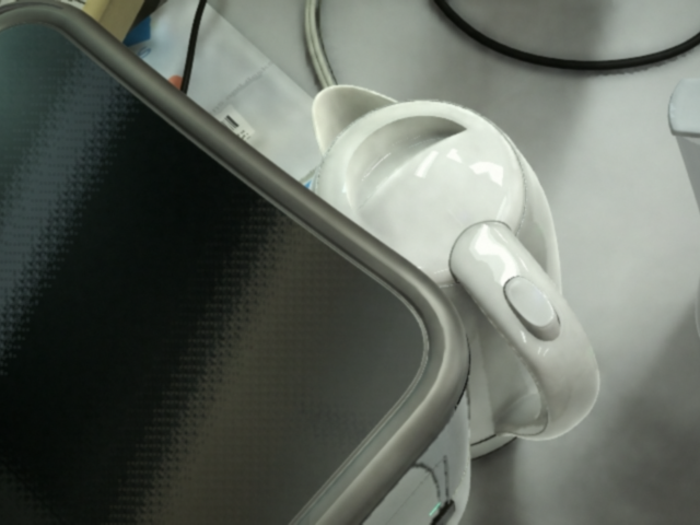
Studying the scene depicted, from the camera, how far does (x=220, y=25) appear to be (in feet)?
3.321

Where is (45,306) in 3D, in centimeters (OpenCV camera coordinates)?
(-8.6, 1.2, 39.3)

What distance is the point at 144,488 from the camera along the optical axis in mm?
369

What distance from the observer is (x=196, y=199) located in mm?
403

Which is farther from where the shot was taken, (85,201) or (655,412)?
(655,412)

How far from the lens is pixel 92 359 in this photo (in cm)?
38.5

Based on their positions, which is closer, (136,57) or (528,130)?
(136,57)

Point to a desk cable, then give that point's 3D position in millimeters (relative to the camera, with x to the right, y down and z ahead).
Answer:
[497, 47], at (103, -151, 982)

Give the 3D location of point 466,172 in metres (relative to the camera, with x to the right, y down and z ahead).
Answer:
(0.057, -0.044, 0.686)

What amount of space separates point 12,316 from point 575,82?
0.648 m

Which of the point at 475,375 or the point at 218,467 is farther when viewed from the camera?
the point at 475,375

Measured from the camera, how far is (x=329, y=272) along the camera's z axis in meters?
0.390

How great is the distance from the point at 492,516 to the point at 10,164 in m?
0.515

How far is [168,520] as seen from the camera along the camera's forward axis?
0.364 metres

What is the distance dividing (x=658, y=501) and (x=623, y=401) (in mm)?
66

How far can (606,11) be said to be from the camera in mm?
994

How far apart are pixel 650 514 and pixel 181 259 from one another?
0.530 m

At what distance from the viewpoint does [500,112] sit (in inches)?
38.13
